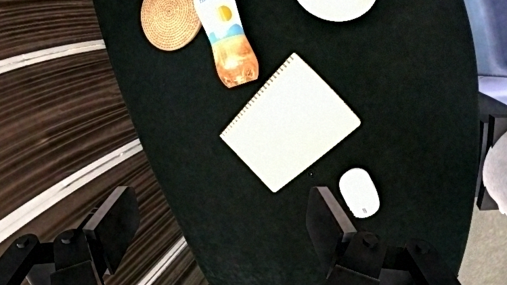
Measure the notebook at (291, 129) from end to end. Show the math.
True size ≈ 15.6 cm
Opposite edges: (256, 92), (319, 158)
Apparent size = sqrt((319 - 256)^2 + (158 - 92)^2) = 91 px
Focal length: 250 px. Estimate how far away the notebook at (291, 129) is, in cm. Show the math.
Depth = focal length * true size / apparent size = 250 * 15.6 / 91 = 42.9 cm
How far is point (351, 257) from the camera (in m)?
0.063
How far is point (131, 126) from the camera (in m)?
1.126
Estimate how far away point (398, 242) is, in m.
0.422
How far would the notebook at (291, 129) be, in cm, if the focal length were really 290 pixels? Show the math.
Depth = focal length * true size / apparent size = 290 * 15.6 / 91 = 49.7 cm
